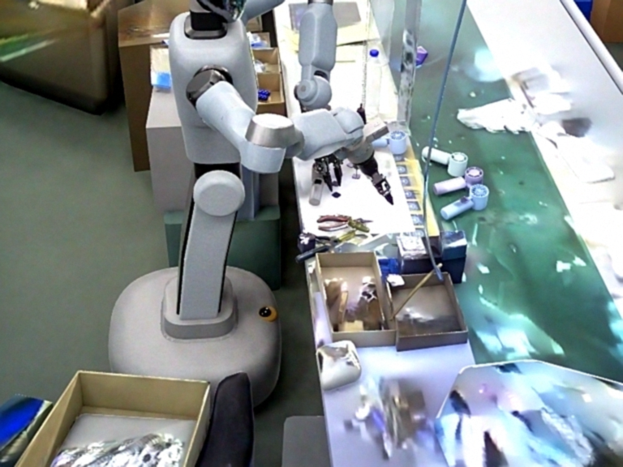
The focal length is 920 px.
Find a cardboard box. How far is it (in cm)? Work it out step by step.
Position in the image: (370, 310)
Opposite edges: (323, 306), (386, 292)
Size in pixels = sqrt((386 - 323)^2 + (306 - 292)^2) = 65 px
Real size: about 16.6 cm
Distance from the camera = focal length * real size / size in pixels = 920 * 16.6 / 65 = 235.0 cm
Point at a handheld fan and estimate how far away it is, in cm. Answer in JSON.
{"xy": [448, 212], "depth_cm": 264.9}
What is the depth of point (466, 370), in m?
2.204
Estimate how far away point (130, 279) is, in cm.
354.3
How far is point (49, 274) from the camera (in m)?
3.554
